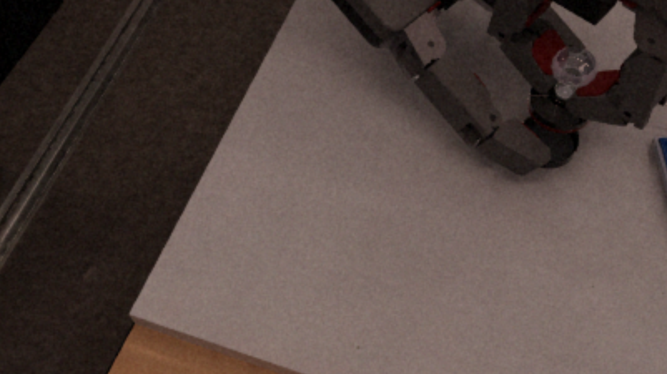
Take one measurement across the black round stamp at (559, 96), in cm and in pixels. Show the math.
True size ≈ 7.1 cm
Endpoints: (555, 132), (567, 46)
Size in pixels = √((567 − 555)² + (132 − 46)²) = 87 px
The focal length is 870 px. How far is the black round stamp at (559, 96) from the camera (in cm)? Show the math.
Depth = focal length × true size / size in pixels = 870 × 7.1 / 87 = 71.0 cm
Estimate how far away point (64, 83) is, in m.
1.67
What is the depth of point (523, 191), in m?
0.74
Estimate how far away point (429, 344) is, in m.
0.67
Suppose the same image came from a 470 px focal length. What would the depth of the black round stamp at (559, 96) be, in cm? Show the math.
Depth = focal length × true size / size in pixels = 470 × 7.1 / 87 = 38.4 cm
